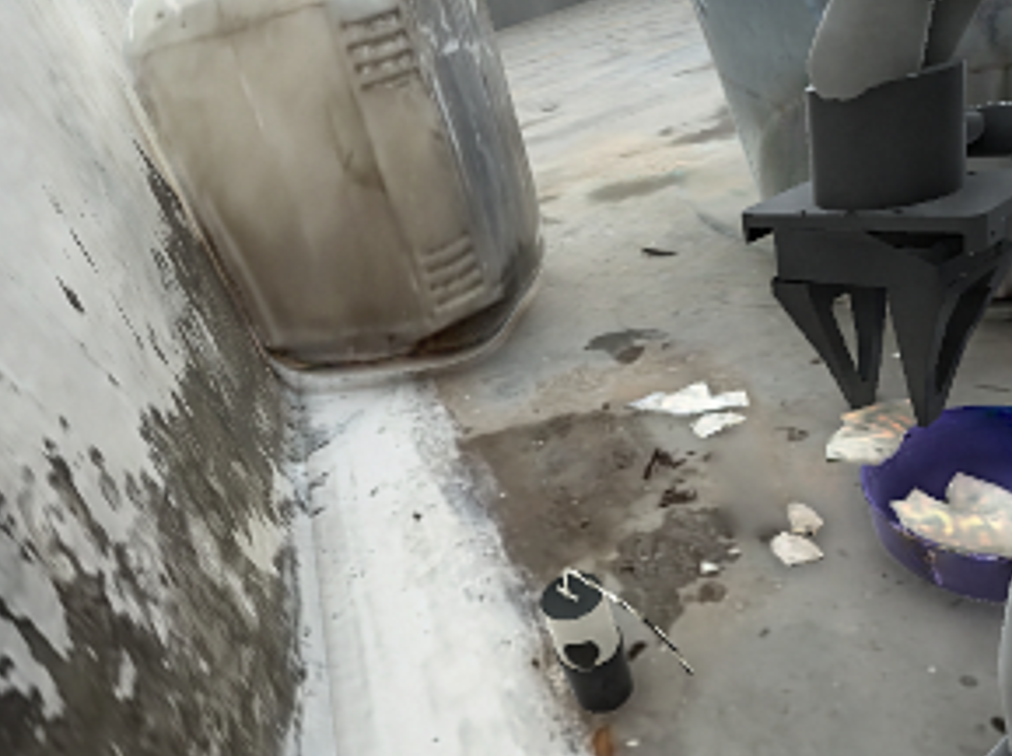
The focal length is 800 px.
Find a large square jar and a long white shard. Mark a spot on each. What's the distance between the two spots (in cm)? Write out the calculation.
Large square jar: at (292, 155), depth ≈ 57.7 cm
Long white shard: at (856, 439), depth ≈ 32.2 cm
Offset across the image ≈ 36.7 cm
Depth offset = 57.7 − 32.2 = 25.5 cm
Distance = √(offset across the image² + depth offset²) = √(36.7² + 25.5²) = 44.7 cm
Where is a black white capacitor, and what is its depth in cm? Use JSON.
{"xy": [565, 614], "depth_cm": 32.1}
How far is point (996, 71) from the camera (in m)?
0.42
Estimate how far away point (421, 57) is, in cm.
55.8
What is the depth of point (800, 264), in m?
0.33
